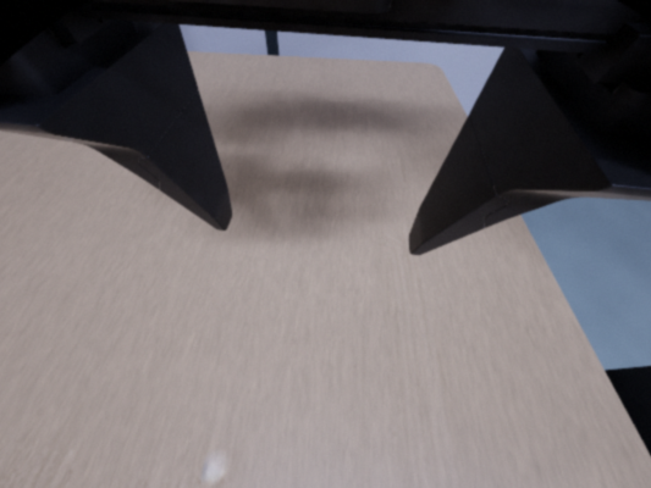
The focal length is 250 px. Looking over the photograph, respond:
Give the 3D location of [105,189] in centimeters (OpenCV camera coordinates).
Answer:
(-24.6, -6.0, 26.2)

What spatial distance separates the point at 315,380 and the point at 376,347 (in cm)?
5.2

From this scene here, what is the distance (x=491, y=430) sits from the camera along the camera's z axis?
0.17 metres

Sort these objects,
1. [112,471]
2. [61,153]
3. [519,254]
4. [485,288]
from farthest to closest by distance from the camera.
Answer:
1. [61,153]
2. [519,254]
3. [485,288]
4. [112,471]

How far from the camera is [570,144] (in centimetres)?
5.0

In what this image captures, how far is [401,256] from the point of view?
9.34 inches

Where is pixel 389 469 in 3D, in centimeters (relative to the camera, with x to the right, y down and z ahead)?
(3.8, 14.0, 15.5)

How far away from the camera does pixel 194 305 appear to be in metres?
0.20

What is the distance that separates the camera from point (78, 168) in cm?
27.7

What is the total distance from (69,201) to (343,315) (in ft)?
1.02

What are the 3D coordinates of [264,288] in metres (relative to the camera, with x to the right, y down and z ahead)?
(-0.055, 0.039, 0.212)

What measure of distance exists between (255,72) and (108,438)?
0.50 meters

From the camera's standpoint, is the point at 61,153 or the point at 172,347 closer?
the point at 172,347

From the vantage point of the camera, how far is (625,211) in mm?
1314

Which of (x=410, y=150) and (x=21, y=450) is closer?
(x=21, y=450)

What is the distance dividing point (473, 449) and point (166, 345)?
224 millimetres

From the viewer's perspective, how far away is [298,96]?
0.38 m

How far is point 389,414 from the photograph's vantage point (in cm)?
17.0

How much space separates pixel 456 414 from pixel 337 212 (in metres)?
0.19

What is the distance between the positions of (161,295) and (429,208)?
0.711 feet

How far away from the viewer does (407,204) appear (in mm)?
273

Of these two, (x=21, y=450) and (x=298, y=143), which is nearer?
(x=21, y=450)

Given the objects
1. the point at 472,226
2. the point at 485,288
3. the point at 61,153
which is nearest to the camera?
the point at 472,226
